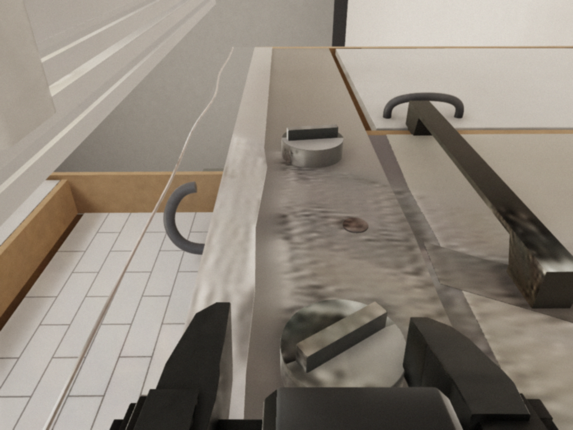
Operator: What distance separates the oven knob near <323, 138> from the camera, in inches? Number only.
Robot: 11.5
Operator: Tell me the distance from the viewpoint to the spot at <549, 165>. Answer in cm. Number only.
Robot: 28.8
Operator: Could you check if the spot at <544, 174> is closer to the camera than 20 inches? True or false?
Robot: true
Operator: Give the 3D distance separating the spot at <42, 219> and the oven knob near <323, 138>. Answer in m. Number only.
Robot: 0.513
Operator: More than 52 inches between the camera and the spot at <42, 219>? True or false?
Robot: false
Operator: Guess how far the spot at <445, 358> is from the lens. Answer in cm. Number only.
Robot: 10.7
